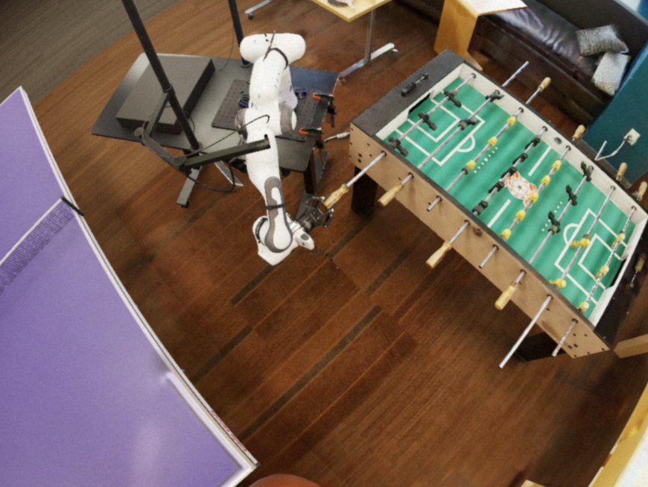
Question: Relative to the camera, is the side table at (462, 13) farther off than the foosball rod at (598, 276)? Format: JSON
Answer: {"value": true}

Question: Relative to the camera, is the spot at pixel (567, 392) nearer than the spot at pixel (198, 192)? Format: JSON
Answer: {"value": true}

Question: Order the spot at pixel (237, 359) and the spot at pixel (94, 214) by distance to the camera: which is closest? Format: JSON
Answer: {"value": "spot at pixel (237, 359)"}

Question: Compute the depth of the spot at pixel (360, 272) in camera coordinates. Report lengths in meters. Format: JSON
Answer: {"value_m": 2.27}

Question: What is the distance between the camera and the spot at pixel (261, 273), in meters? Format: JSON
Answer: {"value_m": 2.28}

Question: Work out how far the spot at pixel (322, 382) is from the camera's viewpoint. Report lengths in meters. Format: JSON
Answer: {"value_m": 2.05}

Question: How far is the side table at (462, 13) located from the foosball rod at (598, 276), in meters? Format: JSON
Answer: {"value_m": 2.02}

